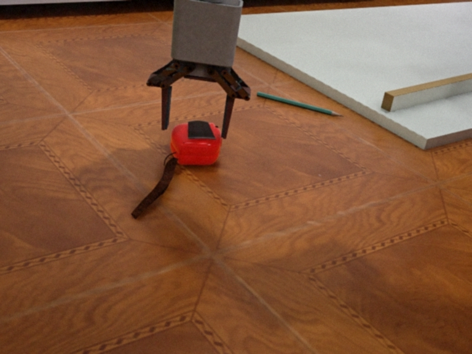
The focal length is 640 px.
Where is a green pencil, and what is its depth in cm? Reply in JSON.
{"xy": [275, 98], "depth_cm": 115.1}
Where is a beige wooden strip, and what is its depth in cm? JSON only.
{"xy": [389, 104], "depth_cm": 112.2}
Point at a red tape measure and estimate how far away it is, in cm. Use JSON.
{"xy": [185, 142], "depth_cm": 88.4}
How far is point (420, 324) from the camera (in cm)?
66.6
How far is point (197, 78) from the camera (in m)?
0.870
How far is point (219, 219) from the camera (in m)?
0.789
